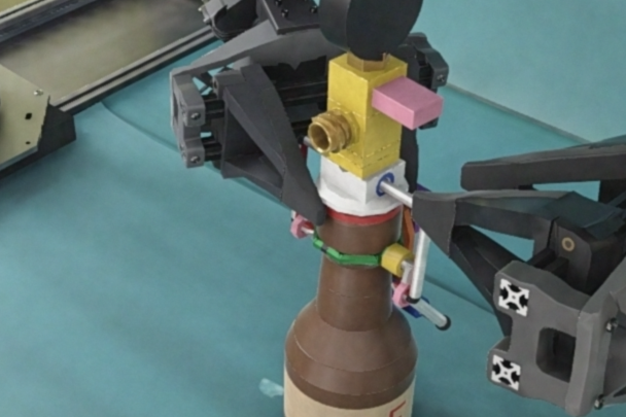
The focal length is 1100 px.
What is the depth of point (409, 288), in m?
0.56
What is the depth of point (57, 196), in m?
0.87
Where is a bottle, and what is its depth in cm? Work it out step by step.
Location: (348, 360)
Edge pixels: (285, 356), (415, 370)
Size in pixels = √((415 - 285)² + (370 - 356)²) = 131 px
True size ≈ 7.3 cm
Depth = focal length × true size / size in pixels = 1100 × 7.3 / 131 = 61.3 cm
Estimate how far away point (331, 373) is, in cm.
59.9
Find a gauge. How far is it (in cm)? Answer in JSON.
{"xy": [352, 16], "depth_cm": 48.0}
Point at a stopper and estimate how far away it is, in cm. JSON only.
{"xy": [364, 195], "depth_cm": 53.9}
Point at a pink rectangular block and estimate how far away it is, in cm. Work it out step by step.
Location: (408, 98)
Edge pixels: (379, 86), (435, 118)
Size in pixels = √((435 - 379)² + (118 - 86)²) = 64 px
True size ≈ 3.0 cm
Depth = focal length × true size / size in pixels = 1100 × 3.0 / 64 = 51.6 cm
